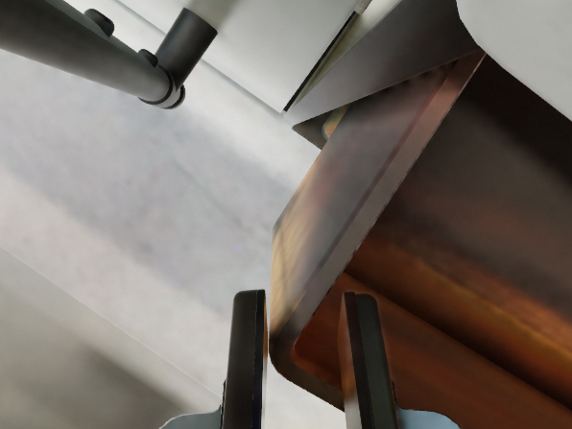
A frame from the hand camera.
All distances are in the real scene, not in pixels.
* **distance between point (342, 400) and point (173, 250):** 0.350 m
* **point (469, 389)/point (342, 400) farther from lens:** point (469, 389)
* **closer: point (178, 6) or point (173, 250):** point (178, 6)
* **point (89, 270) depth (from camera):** 0.445 m
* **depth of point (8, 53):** 0.413 m
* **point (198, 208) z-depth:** 0.441 m
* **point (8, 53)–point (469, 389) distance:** 0.433 m
